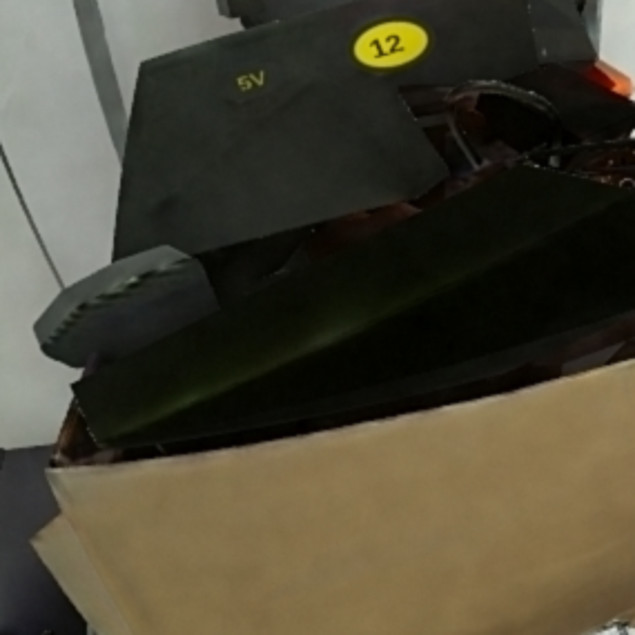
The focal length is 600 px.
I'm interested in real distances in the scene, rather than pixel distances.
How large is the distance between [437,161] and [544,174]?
14.9 cm

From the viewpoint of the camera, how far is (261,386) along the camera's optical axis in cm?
19.8

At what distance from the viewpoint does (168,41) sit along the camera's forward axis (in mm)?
560

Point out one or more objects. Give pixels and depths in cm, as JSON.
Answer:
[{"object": "flat black box", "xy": [243, 114], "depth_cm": 29.5}]

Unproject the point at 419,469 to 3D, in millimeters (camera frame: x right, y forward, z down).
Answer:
(37, 222, 59)

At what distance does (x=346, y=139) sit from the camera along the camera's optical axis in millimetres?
311

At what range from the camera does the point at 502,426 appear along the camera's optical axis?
21.5 cm

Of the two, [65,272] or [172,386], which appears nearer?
[172,386]

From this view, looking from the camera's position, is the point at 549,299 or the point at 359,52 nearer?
the point at 549,299

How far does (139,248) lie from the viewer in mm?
293

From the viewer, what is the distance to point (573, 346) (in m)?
0.280

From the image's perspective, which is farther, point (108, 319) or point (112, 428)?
point (108, 319)

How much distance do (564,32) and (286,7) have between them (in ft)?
0.735

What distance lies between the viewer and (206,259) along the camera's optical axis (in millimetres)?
371

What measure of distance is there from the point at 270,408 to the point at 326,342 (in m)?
0.037

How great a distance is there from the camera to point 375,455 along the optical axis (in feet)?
0.718

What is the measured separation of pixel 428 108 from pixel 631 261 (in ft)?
0.855

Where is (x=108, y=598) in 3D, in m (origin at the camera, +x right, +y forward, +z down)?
(-0.100, 0.244, 0.129)
